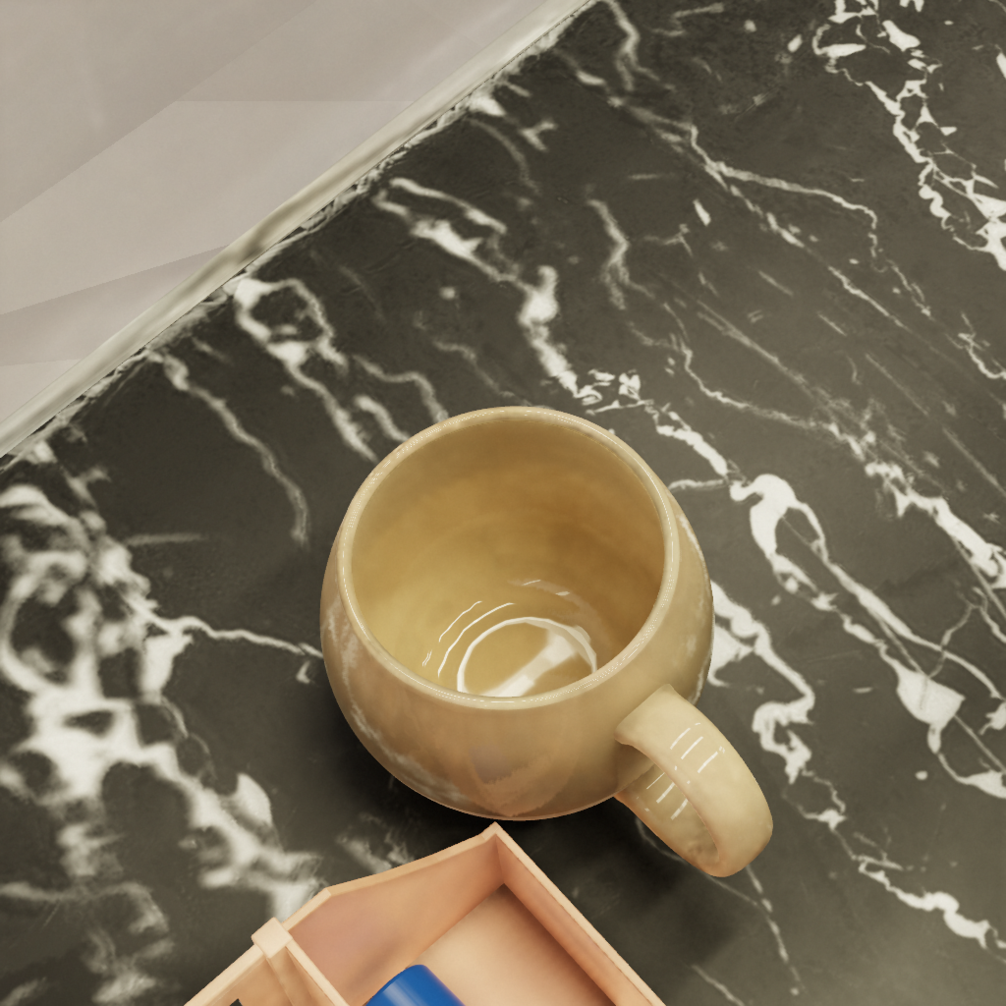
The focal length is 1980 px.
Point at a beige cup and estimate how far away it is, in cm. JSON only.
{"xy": [481, 531], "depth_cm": 56.7}
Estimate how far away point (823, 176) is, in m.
0.65
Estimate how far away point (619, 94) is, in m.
0.67
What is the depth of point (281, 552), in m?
0.59
